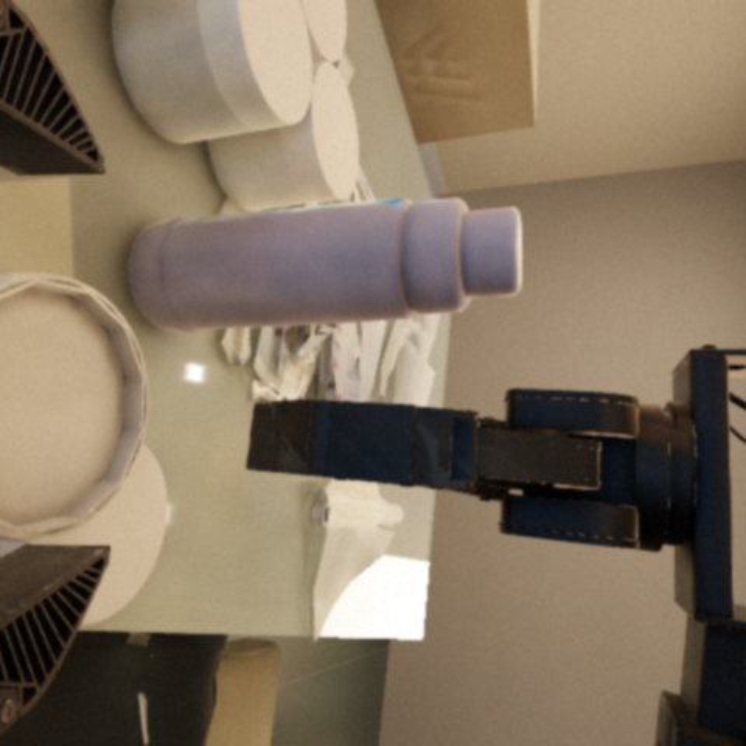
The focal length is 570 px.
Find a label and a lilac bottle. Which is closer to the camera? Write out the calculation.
Label: at (407, 379), depth: about 91.7 cm
Lilac bottle: at (195, 261), depth: about 33.9 cm
Compare the depths: 33.9 < 91.7
Answer: lilac bottle
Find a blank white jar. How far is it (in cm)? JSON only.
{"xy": [171, 64], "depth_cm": 34.0}
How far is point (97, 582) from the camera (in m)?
0.158
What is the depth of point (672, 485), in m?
0.197
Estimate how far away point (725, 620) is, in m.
0.190
